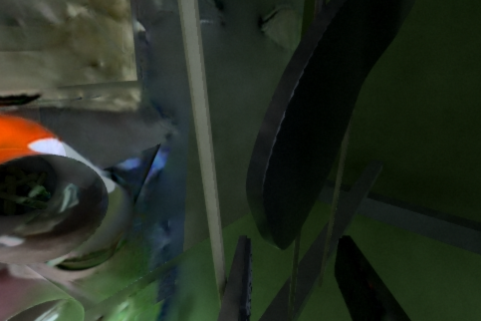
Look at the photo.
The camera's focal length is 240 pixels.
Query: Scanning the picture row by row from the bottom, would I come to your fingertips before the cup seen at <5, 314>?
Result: No.
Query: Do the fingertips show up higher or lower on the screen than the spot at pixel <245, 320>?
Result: The fingertips are higher in the photo.
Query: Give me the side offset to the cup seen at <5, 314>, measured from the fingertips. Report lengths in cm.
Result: That's 19.9 cm to the left.
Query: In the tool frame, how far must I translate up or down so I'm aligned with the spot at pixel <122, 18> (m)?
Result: In the gripper's own frame, the vertical correction needed to align with the spot at pixel <122, 18> is 0.150 m up.
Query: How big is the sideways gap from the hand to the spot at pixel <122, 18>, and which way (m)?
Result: 0.155 m to the left to line up with the spot at pixel <122, 18>.
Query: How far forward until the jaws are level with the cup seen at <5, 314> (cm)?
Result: Something like 2.1 cm.
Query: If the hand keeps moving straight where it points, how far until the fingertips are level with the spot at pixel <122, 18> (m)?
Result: 0.178 m along the approach axis.
